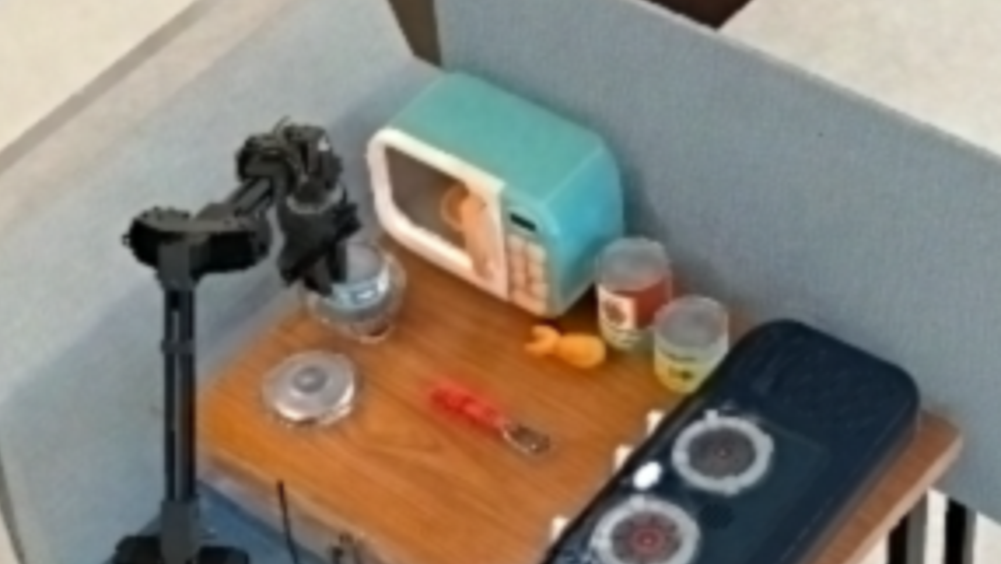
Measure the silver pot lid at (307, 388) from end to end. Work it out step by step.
Physical size ≈ 9.5 cm
Edges: (259, 388), (364, 388)
Apparent size = 364 − 259 = 105 px
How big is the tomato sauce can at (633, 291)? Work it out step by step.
Physical size ≈ 10.3 cm
Edges: (633, 239), (633, 352)
Apparent size = 352 − 239 = 113 px
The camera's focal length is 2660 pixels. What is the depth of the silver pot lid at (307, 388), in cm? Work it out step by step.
Distance from the camera = focal length × physical size / apparent size = 2660 × 9.5 / 105 = 240.7 cm
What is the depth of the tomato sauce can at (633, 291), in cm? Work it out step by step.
Distance from the camera = focal length × physical size / apparent size = 2660 × 10.3 / 113 = 242.5 cm
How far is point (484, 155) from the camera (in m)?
2.394
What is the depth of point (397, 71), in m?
2.636
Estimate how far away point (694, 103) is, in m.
2.303
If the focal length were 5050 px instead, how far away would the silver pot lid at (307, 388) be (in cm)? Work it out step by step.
Distance from the camera = focal length × physical size / apparent size = 5050 × 9.5 / 105 = 456.9 cm
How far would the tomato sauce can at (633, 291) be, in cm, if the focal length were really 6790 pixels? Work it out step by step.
Distance from the camera = focal length × physical size / apparent size = 6790 × 10.3 / 113 = 618.9 cm
